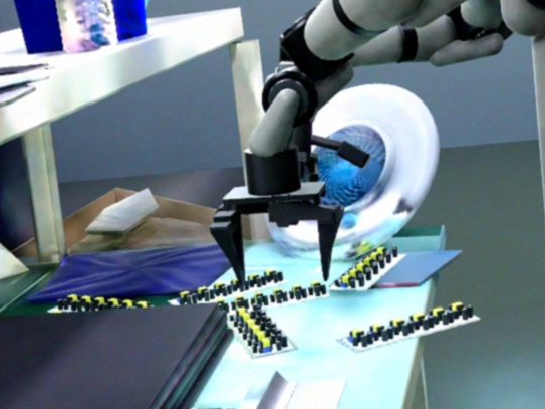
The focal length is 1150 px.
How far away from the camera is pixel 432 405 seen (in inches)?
123.86

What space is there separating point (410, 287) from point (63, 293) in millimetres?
587

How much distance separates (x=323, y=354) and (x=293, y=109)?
1.446 feet

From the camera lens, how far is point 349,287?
1723 mm

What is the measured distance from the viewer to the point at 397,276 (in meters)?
1.752

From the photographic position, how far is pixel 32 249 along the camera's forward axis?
3400 millimetres

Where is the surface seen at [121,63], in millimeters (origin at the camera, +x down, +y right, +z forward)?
(-175, -188, 1432)

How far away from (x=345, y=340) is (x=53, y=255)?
2.672 feet

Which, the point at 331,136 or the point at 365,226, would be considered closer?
the point at 365,226

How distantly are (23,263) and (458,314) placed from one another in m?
0.962

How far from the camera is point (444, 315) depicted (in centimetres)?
152.7

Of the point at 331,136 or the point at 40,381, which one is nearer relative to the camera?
the point at 40,381

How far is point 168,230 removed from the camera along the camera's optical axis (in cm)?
352.4

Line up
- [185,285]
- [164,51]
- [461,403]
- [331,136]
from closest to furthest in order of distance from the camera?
[164,51] → [185,285] → [331,136] → [461,403]

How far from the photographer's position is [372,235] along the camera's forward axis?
1.879m

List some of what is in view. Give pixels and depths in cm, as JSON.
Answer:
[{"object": "long black slab", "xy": [179, 386], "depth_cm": 133.5}, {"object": "circuit board panel", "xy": [367, 277], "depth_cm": 174.4}, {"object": "bottle", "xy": [91, 2], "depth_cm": 140.2}]

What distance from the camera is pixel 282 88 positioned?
3.821ft

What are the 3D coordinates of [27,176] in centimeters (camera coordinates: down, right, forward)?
(-5.2, -45.2, 211.8)
